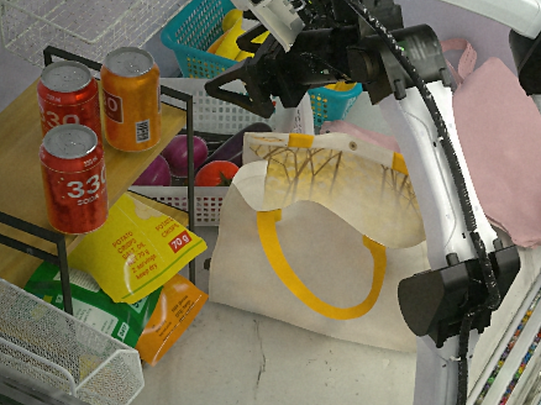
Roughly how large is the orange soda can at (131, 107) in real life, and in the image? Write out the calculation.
Physical size ≈ 12.3 cm
Edges: (129, 46), (133, 153)
Size in pixels = √((133 - 129)² + (153 - 46)²) = 107 px
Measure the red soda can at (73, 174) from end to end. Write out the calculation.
Physical size ≈ 12.3 cm
Edges: (69, 123), (78, 235)
Size in pixels = √((78 - 69)² + (235 - 123)²) = 112 px
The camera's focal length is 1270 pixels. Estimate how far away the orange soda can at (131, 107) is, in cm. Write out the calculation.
Depth = focal length · physical size / size in pixels = 1270 · 12.3 / 107 = 146.0 cm
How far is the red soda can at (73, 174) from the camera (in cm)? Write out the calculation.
Depth = focal length · physical size / size in pixels = 1270 · 12.3 / 112 = 139.5 cm
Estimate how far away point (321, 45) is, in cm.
133.0
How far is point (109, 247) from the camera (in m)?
1.528
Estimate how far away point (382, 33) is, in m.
1.193
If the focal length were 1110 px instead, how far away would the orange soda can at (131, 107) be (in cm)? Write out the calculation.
Depth = focal length · physical size / size in pixels = 1110 · 12.3 / 107 = 127.6 cm
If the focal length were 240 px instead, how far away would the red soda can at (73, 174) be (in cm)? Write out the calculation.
Depth = focal length · physical size / size in pixels = 240 · 12.3 / 112 = 26.4 cm
